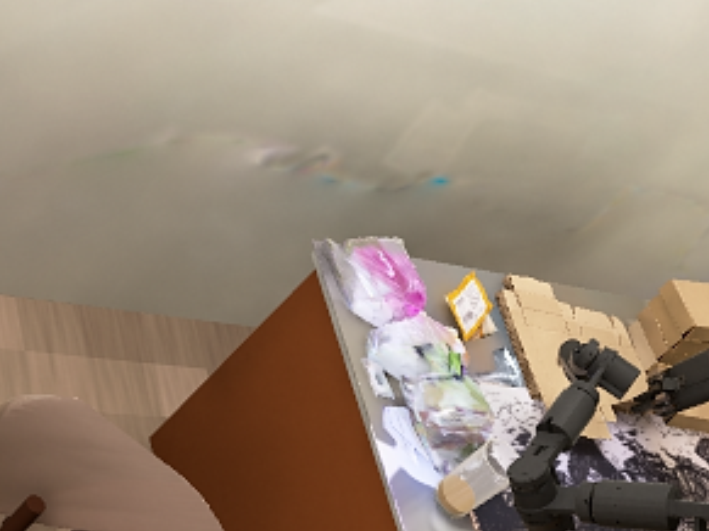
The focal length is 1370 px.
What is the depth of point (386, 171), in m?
3.064
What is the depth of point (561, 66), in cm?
291.5
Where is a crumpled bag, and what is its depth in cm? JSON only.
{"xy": [437, 415], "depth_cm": 247.7}
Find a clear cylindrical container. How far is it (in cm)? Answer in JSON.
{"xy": [476, 471], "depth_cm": 232.1}
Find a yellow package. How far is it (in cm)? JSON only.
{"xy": [461, 300], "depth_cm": 271.8}
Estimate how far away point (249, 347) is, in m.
2.801
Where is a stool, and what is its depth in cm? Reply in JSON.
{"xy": [18, 468], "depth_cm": 232.6}
